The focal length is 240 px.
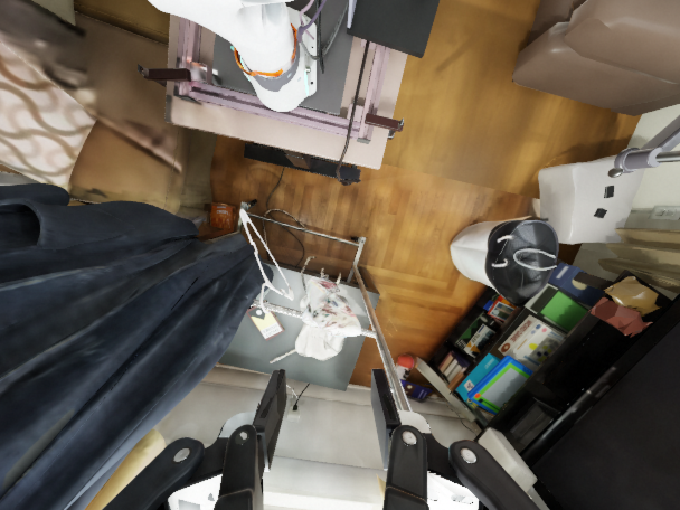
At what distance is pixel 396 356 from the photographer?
1.69m

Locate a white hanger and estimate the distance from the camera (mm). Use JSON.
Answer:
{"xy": [243, 216], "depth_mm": 689}

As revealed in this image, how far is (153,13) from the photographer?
2.748 ft

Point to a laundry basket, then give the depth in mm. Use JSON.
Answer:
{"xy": [479, 255], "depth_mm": 1288}

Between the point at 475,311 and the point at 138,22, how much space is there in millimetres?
2172

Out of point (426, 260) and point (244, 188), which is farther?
point (426, 260)

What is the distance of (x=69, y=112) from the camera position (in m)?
0.80

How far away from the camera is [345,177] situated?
130.3 cm

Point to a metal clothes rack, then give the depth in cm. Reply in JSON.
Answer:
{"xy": [390, 368], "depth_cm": 53.0}

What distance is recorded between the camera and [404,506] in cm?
6.1

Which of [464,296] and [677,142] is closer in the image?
[677,142]

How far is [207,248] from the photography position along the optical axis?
2.352 feet

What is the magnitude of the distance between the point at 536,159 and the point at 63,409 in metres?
2.05

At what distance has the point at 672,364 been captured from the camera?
880 millimetres

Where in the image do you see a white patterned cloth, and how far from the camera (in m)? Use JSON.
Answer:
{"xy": [319, 308], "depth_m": 0.667}

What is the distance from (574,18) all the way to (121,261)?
67.74 inches

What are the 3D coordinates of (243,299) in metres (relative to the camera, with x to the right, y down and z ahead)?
(-0.248, 0.115, 0.599)

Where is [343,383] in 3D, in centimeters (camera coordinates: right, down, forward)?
(2.0, 65.6, 119.1)

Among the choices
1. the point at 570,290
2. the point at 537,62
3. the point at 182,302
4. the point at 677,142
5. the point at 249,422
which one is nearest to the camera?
the point at 249,422

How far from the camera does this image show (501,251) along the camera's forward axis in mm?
1122

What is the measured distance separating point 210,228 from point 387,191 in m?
1.10
